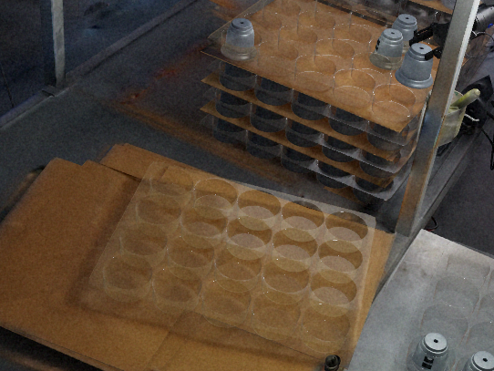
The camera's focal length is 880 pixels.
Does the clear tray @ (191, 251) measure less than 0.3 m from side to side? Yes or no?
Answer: No
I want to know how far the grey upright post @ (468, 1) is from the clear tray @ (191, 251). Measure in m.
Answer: 0.80
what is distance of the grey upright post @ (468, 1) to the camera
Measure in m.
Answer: 1.75
